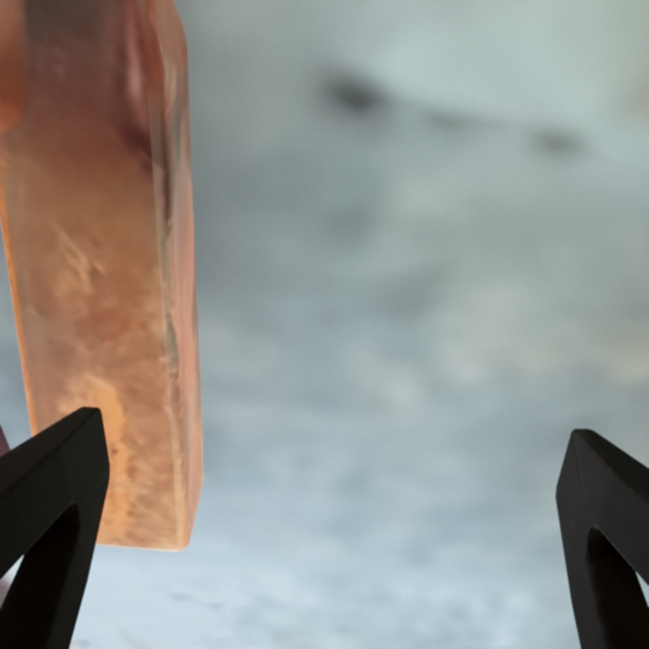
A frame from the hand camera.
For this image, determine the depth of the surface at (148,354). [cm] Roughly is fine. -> That's 19 centimeters.
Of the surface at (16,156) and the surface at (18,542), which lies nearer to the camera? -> The nearer one is the surface at (18,542).
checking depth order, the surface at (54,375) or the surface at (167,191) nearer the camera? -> That's the surface at (167,191).
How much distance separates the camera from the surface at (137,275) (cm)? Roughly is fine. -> Somewhere near 17 centimeters.
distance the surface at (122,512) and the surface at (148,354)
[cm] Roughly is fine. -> The distance is about 7 centimeters.
